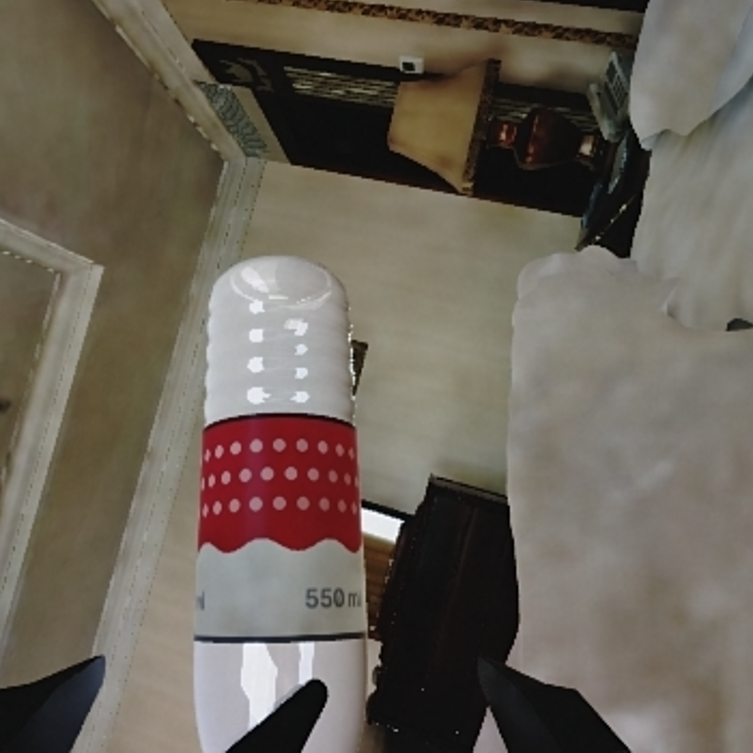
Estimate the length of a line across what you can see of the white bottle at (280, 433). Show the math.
Actual span ≈ 15.9 cm
Opposite edges: (280, 256), (280, 703)
Span in pixels = 703 − 256 = 447 px
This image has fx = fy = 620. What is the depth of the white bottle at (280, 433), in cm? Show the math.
Depth = focal length × actual span ÷ span in pixels = 620 × 15.9 ÷ 447 = 22.1 cm
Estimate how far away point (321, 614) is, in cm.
20.4
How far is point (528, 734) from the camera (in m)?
0.129
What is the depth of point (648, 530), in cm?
48.5
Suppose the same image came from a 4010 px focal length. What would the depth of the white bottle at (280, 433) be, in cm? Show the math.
Depth = focal length × actual span ÷ span in pixels = 4010 × 15.9 ÷ 447 = 142.6 cm
